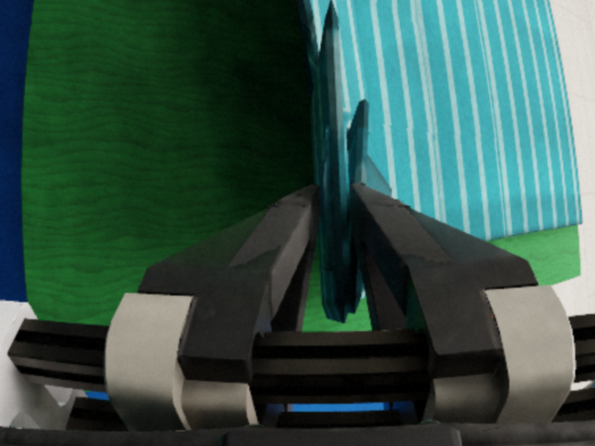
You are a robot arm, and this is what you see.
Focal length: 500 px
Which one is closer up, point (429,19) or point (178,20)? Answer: Point (178,20)
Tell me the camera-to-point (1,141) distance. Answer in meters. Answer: 0.278 m
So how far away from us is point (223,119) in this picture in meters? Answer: 0.260 m
